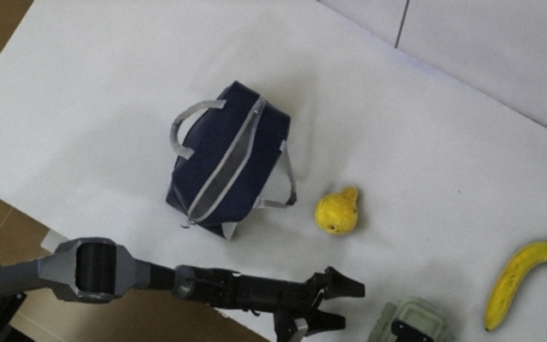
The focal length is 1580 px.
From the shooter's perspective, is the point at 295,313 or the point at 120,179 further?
the point at 120,179

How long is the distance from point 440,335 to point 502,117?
41.9 cm

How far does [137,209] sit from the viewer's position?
2.798m

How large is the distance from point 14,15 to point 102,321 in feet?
2.438

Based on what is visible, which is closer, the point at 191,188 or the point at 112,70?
the point at 191,188

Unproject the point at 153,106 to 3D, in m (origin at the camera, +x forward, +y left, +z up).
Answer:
(2.835, 0.216, 0.116)

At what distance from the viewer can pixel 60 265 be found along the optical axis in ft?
7.993

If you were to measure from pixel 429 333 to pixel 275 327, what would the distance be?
27.4cm

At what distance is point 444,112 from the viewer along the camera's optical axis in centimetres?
283.2

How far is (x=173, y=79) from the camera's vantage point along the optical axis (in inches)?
112.02

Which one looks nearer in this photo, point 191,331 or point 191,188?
point 191,188

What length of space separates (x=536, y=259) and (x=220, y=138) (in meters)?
0.597

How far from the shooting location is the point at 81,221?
279.5cm

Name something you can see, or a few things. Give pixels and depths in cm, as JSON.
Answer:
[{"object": "dark blue lunch bag", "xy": [242, 166], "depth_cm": 260.1}, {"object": "yellow banana", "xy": [514, 268], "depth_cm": 273.6}, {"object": "yellow fruit", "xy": [337, 212], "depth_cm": 272.7}]

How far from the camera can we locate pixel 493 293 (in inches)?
107.73

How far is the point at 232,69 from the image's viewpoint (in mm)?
2849

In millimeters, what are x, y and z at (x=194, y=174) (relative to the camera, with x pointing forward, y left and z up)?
(2610, 131, -6)

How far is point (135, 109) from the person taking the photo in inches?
111.59
